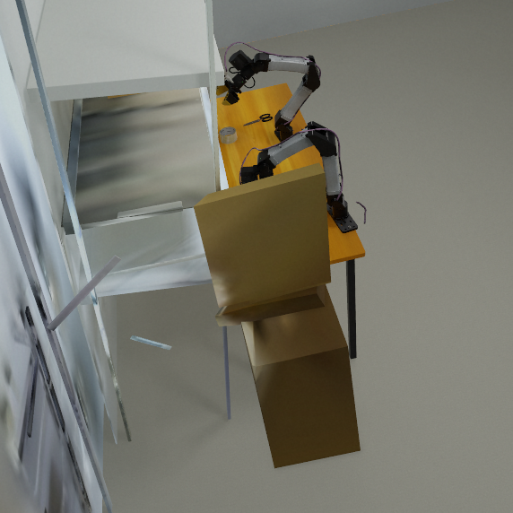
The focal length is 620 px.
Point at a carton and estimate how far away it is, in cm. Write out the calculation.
Location: (308, 358)
Opposite edges: (255, 387), (350, 365)
Apparent size = √((350 − 255)² + (387 − 365)²) = 98 px
Actual size ≈ 34.4 cm
Distance = focal length × actual size / apparent size = 620 × 34.4 / 98 = 217.6 cm
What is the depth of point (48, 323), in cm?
175.7
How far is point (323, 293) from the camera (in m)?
2.273
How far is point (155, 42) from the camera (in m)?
1.847
